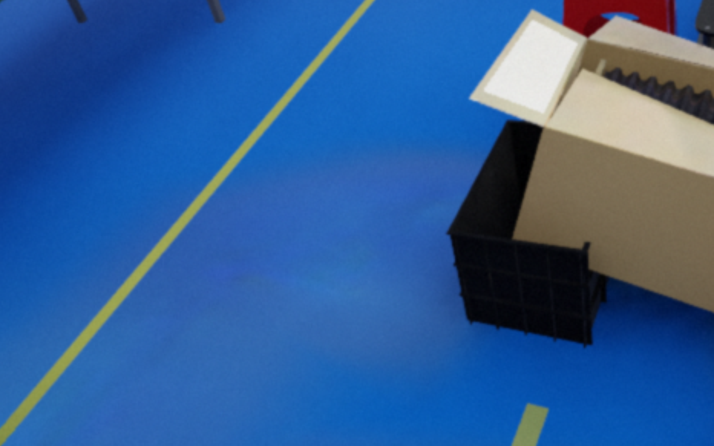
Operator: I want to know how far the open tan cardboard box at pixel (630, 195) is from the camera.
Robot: It's about 1.60 m away.
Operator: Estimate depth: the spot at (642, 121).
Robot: About 1.61 m from the camera.
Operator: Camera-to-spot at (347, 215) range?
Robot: About 2.49 m.
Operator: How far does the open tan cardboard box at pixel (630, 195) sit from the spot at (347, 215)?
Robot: About 1.06 m, straight-line.
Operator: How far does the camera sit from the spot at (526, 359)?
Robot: Close to 1.92 m.
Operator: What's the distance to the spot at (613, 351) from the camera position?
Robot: Maybe 1.88 m.
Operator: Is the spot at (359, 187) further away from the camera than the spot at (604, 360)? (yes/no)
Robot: yes
